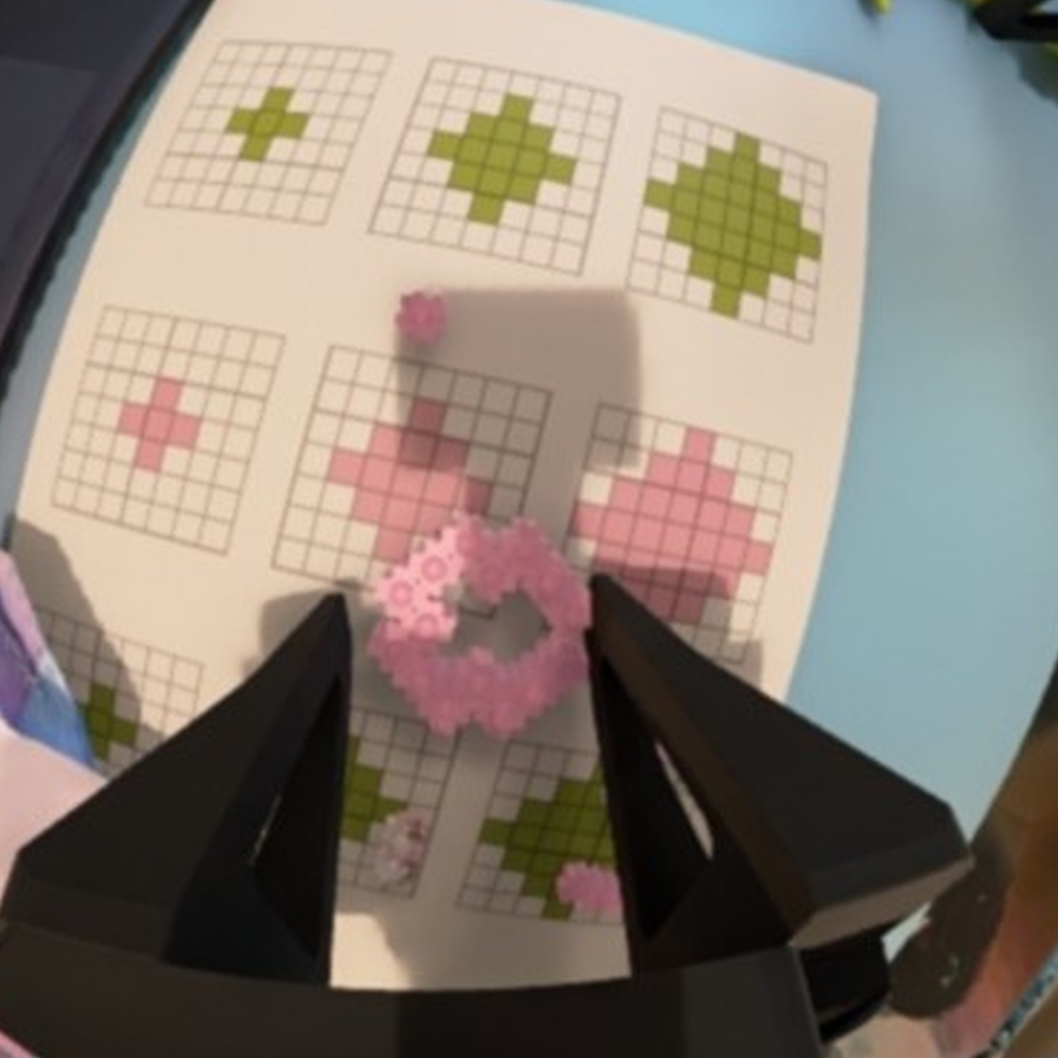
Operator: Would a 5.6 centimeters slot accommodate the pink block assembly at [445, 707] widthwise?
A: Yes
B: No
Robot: A: Yes
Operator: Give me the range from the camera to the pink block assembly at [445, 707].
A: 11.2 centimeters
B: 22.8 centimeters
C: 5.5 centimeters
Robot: A: 11.2 centimeters
